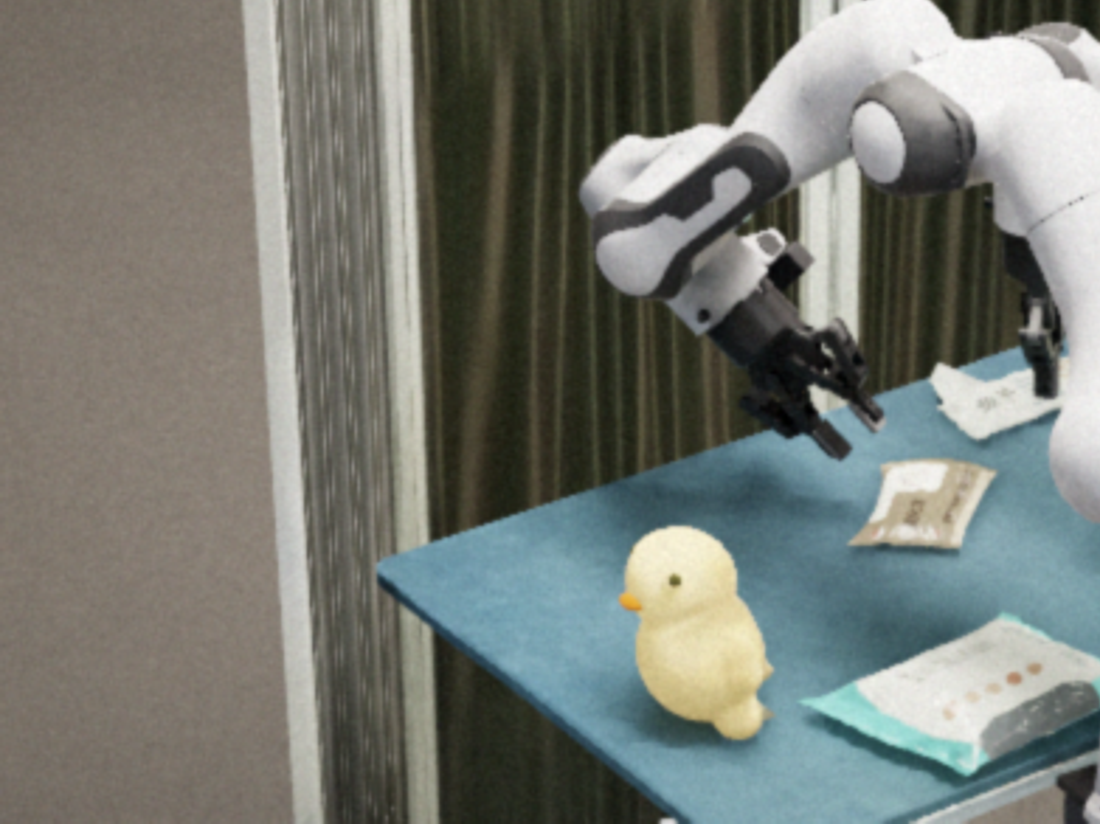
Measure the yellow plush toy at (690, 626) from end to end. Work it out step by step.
Actual span ≈ 18.2 cm
Edges: (656, 532), (730, 736)
Span in the image = √((730 − 656)² + (736 − 532)²) = 217 px
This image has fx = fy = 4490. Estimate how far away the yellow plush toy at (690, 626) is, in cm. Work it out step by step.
Depth = focal length × actual span ÷ span in the image = 4490 × 18.2 ÷ 217 = 376.6 cm
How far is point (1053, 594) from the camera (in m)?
3.972
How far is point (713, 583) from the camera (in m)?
3.723
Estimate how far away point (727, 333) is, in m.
4.031
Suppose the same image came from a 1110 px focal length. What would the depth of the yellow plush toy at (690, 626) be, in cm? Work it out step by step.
Depth = focal length × actual span ÷ span in the image = 1110 × 18.2 ÷ 217 = 93.1 cm
